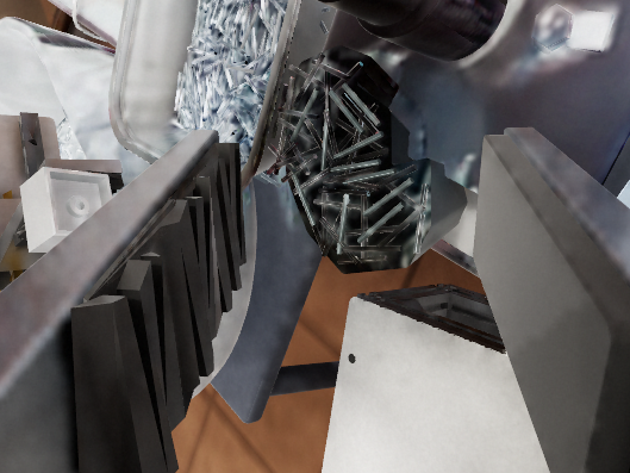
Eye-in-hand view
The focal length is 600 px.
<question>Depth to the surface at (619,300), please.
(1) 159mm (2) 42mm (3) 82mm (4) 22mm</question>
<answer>(2) 42mm</answer>
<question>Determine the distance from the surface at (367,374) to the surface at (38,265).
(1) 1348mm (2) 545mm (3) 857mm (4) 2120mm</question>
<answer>(2) 545mm</answer>
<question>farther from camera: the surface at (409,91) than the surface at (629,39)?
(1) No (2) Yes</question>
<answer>(2) Yes</answer>
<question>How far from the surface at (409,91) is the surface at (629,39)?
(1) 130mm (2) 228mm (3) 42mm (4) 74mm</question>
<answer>(4) 74mm</answer>
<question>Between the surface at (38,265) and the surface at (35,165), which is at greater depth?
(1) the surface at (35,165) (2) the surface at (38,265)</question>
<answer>(1) the surface at (35,165)</answer>
